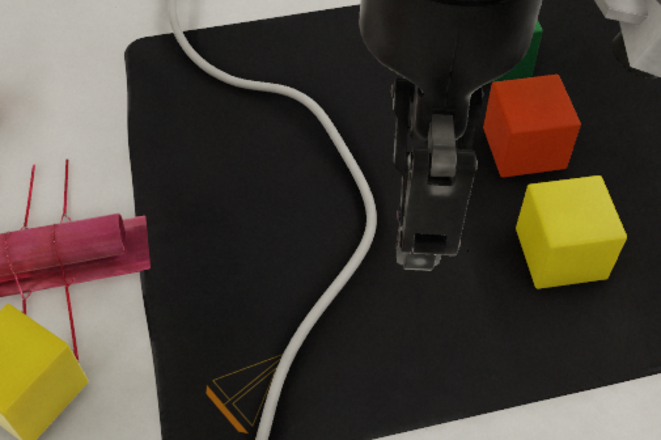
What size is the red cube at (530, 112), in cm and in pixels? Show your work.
Actual span: about 6.7 cm
Edge pixels: (526, 78), (537, 172)
Span in the image = sqrt((537 - 526)^2 + (172 - 78)^2) = 95 px
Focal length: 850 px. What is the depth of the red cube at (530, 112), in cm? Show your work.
Depth = focal length * actual span / span in the image = 850 * 6.7 / 95 = 59.9 cm
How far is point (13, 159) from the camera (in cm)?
62.6
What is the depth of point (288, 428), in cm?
49.7
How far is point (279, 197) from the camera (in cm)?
60.1
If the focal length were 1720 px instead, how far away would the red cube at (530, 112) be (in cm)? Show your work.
Depth = focal length * actual span / span in the image = 1720 * 6.7 / 95 = 121.3 cm
